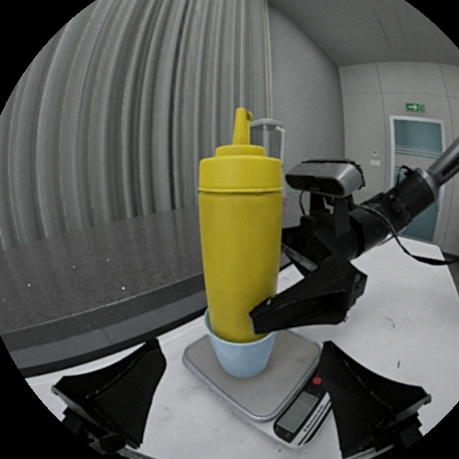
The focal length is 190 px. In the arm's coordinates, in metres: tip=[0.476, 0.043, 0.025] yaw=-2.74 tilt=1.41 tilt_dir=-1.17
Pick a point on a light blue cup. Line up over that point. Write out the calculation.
Light blue cup: at (228, 356)
Where the gripper would land: (245, 410)
Error right in the image: about -0.015 m
Error up in the image: about 0.038 m
Image right, in the arm's axes = (cos(yaw), sin(yaw)) = (cos(-2.74), sin(-2.74)) = (-0.920, -0.391)
Image up, in the arm's axes = (-sin(yaw), cos(yaw)) = (0.391, -0.920)
Move = error right * image right + error up * image up = -0.015 * (-0.920, -0.391) + 0.038 * (0.391, -0.920) = (0.029, -0.029) m
Goal = tip + move = (0.476, 0.043) + (0.029, -0.029) = (0.505, 0.014) m
Distance to move = sqrt(0.029^2 + (-0.029)^2) = 0.041 m
Lined up before the move (within 0.02 m)? 0.041 >= 0.02, so no
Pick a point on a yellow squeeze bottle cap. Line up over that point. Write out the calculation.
Yellow squeeze bottle cap: at (245, 163)
Where the gripper would land: (245, 410)
Error right in the image: about 0.003 m
Error up in the image: about 0.041 m
Image right, in the arm's axes = (cos(yaw), sin(yaw)) = (cos(-2.74), sin(-2.74)) = (-0.920, -0.391)
Image up, in the arm's axes = (-sin(yaw), cos(yaw)) = (0.391, -0.920)
Move = error right * image right + error up * image up = 0.003 * (-0.920, -0.391) + 0.041 * (0.391, -0.920) = (0.013, -0.039) m
Goal = tip + move = (0.476, 0.043) + (0.013, -0.039) = (0.489, 0.004) m
Distance to move = sqrt(0.013^2 + (-0.039)^2) = 0.041 m
Lined up before the move (within 0.02 m)? 0.041 >= 0.02, so no
